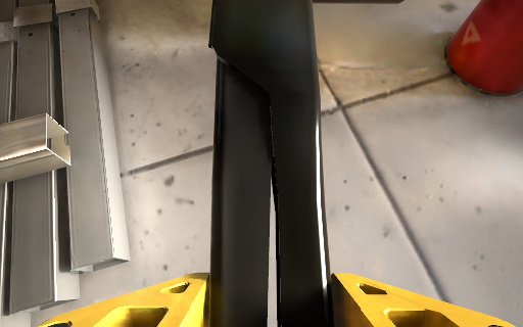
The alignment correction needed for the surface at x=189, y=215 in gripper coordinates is 5 centimetres left and 4 centimetres down.
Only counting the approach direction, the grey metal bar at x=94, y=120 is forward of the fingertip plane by 12 centimetres.
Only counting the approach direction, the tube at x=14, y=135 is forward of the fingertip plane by 9 centimetres.
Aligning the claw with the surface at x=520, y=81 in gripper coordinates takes 18 centimetres right and 4 centimetres up.
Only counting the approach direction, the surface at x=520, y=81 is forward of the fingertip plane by 15 centimetres.
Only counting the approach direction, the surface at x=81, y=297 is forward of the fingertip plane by 7 centimetres.
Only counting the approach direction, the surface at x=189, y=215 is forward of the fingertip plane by 10 centimetres.
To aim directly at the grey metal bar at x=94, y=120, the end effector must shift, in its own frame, up.
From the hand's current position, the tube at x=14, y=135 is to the left.
